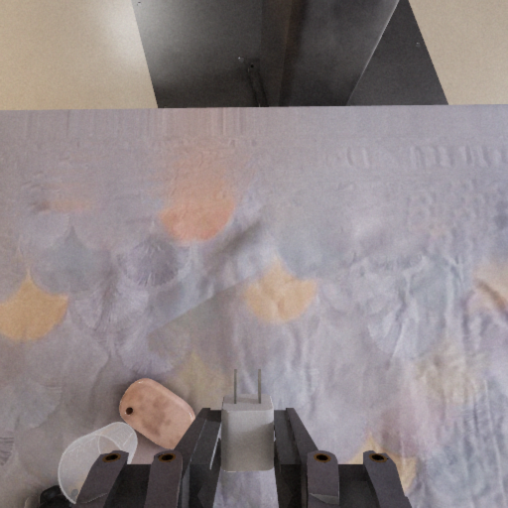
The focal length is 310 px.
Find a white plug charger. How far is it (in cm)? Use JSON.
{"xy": [253, 444], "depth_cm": 15.2}
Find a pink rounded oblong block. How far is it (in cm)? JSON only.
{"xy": [155, 422], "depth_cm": 22.5}
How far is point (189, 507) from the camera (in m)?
0.113
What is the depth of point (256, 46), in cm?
64.3
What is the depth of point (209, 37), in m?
0.646
